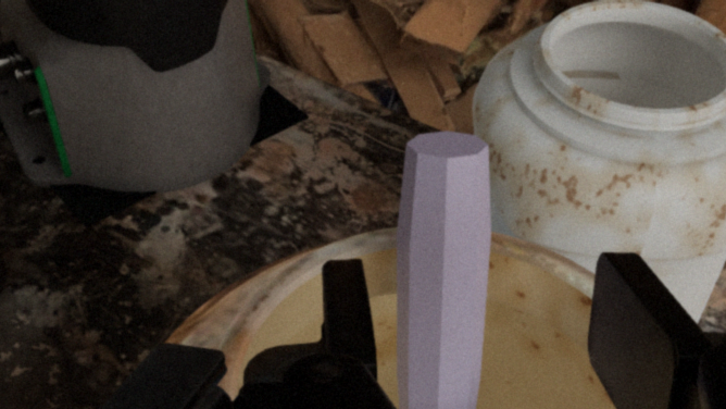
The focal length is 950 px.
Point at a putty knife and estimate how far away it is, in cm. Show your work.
Position in the image: (434, 342)
Opposite edges: (396, 300), (485, 306)
Apparent span = √((485 - 396)² + (306 - 300)²) = 89 px
Physical span ≈ 2.3 cm
Depth = focal length × physical span / apparent span = 950 × 2.3 / 89 = 24.6 cm
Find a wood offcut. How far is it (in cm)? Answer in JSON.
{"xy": [351, 67], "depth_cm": 122.3}
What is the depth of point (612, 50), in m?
0.469
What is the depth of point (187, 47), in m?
0.544
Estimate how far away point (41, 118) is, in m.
0.605
